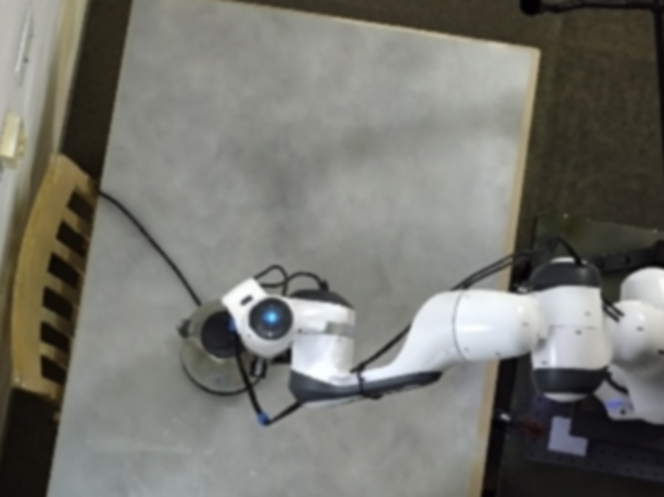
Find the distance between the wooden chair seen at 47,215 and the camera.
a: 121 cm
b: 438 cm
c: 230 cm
b

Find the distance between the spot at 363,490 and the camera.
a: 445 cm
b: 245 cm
a

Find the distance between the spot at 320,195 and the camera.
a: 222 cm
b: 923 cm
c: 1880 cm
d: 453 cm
d

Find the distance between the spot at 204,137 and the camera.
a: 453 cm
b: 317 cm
a

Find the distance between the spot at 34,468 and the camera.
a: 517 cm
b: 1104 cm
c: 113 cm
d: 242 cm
a

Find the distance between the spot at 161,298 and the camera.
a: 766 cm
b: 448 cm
b

